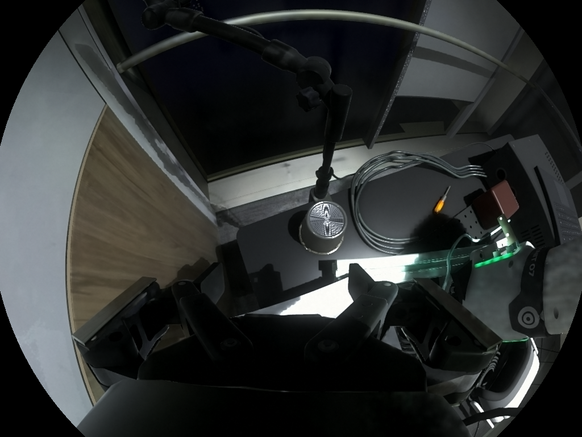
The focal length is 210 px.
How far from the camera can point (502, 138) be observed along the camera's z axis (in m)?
0.425

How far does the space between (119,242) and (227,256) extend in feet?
2.522

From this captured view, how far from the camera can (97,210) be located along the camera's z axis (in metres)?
0.256

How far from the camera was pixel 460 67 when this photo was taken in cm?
67.7

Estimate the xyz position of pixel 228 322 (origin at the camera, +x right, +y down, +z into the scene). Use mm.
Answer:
(-19, 32, 57)

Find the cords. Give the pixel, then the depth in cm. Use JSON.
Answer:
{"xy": [355, 175], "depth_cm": 34.9}

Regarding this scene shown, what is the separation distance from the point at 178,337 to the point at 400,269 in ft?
1.650

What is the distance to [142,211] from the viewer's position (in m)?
0.416

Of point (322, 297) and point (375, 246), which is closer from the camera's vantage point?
point (322, 297)

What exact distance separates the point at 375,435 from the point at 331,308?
0.798 ft

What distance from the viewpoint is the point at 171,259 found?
507mm

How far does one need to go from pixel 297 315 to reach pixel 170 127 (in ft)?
3.137

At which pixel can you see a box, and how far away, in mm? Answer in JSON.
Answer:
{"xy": [491, 202], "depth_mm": 271}

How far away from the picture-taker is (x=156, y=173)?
524 millimetres

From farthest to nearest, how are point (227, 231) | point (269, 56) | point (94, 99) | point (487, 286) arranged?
point (227, 231) > point (94, 99) > point (487, 286) > point (269, 56)

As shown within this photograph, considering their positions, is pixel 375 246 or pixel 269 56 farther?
pixel 375 246

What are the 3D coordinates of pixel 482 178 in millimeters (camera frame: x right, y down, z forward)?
(492, -101, 361)

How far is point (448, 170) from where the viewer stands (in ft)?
1.138

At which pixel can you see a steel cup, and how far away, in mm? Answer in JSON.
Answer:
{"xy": [323, 233], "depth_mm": 261}

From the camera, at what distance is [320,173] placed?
28.0 cm
